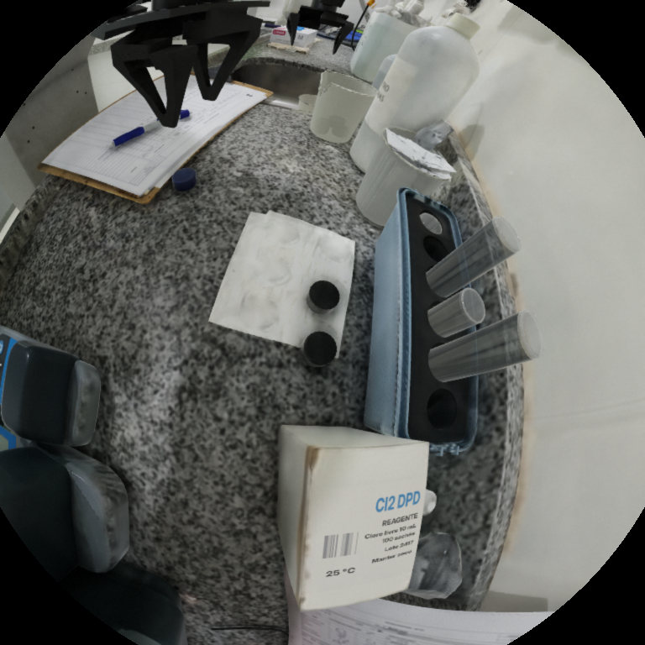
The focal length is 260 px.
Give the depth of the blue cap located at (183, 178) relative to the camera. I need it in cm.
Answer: 20.2 centimeters
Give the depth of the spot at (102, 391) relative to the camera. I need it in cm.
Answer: 14.0 centimeters
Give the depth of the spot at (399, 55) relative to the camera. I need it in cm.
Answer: 15.0 centimeters
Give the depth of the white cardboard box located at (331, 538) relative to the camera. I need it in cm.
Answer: 7.0 centimeters
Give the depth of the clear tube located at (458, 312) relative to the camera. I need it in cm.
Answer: 13.3 centimeters
